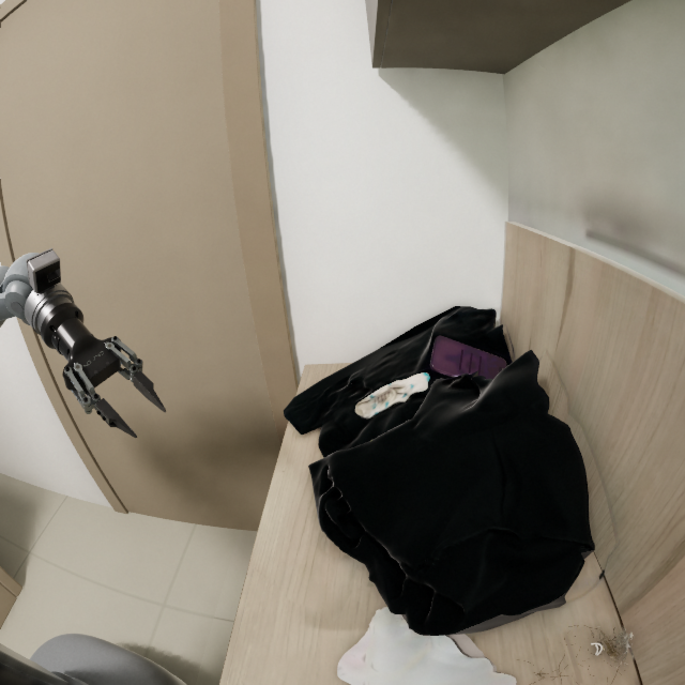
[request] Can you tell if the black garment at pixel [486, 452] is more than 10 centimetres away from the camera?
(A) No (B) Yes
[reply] B
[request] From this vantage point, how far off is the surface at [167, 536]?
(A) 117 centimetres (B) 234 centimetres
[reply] A
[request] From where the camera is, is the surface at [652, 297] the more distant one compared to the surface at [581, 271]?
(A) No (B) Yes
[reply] A
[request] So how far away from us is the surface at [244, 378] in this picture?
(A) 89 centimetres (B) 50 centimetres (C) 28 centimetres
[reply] A
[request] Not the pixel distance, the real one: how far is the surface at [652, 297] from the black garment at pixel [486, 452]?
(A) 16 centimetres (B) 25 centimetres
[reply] B
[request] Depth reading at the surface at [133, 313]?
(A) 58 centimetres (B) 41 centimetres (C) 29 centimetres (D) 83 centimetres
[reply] D
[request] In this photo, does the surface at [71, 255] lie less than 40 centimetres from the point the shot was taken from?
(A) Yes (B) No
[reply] B
